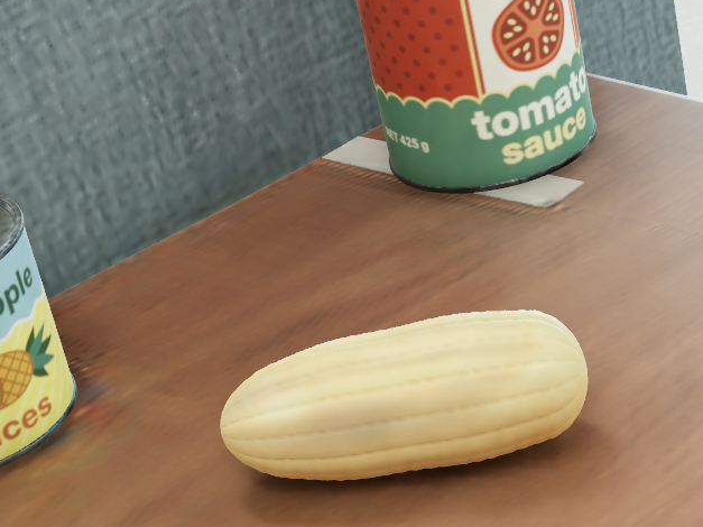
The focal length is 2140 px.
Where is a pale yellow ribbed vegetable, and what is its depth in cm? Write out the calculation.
Location: (306, 409)
Opposite edges: (220, 428), (586, 368)
Size in pixels = √((586 − 220)² + (428 − 368)²) = 371 px
Actual size ≈ 8.7 cm
Distance from the camera = focal length × actual size / size in pixels = 2140 × 8.7 / 371 = 50.2 cm
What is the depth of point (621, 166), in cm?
63.3
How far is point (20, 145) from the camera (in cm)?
62.2
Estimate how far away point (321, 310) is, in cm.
59.4
